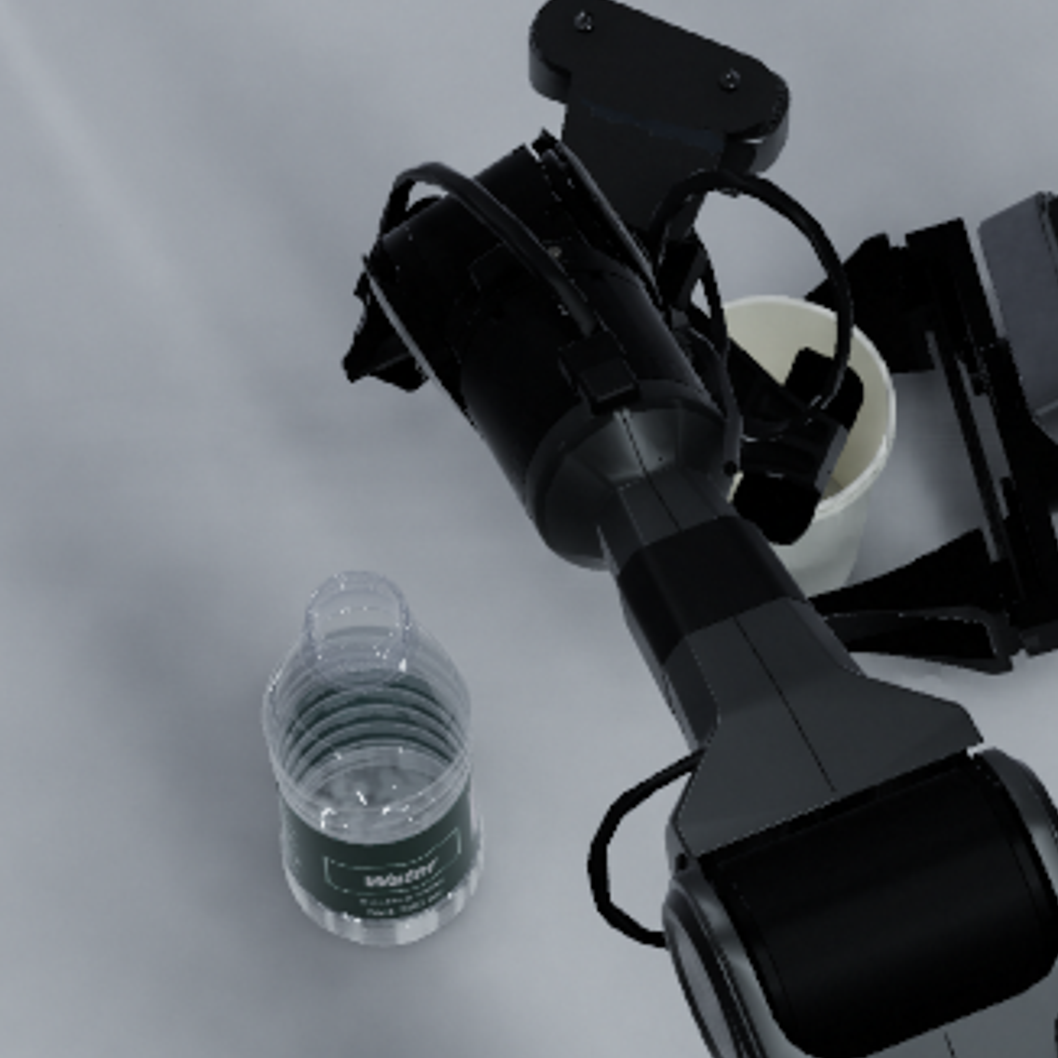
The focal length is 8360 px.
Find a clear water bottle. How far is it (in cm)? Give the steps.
Location: (378, 812)
Opposite edges: (273, 765), (470, 747)
Size in pixels = sqrt((470 - 273)^2 + (765 - 747)^2) = 198 px
Physical size: about 5.8 cm
Distance = focal length * physical size / size in pixels = 8360 * 5.8 / 198 = 244.9 cm
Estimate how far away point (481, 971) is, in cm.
253.4
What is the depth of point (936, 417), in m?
2.620
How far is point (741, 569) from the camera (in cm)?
212.6
